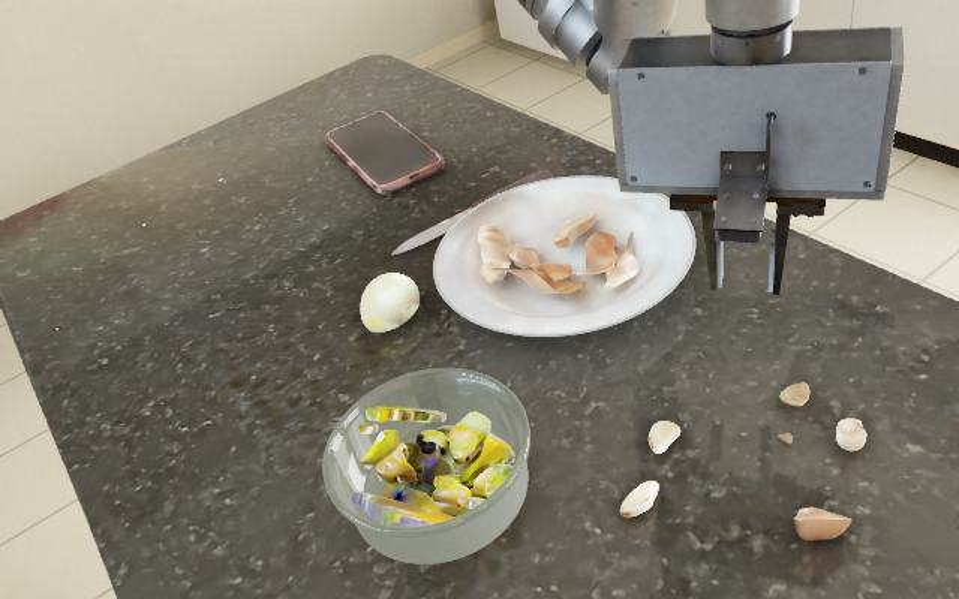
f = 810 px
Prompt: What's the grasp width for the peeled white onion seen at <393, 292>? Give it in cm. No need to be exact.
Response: 5

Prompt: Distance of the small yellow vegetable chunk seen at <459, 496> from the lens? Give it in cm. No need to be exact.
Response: 51

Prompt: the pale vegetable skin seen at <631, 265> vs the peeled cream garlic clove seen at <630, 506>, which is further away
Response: pale vegetable skin

